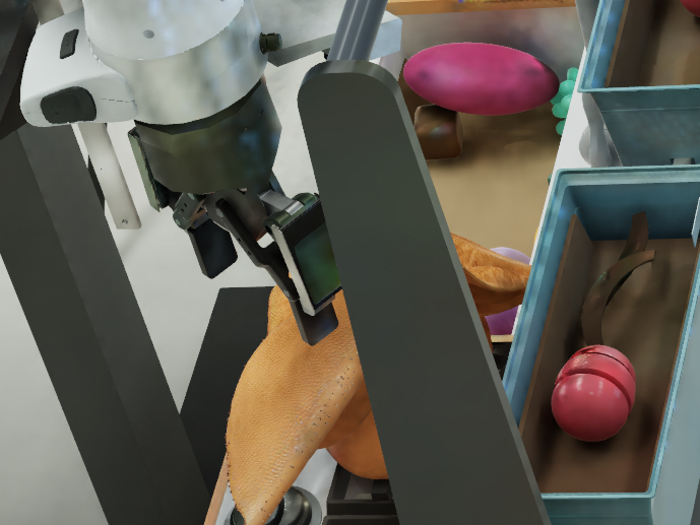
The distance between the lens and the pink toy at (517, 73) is 2.76 metres.
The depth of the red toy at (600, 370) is 2.24 metres.
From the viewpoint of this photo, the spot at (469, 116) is 2.82 metres away.
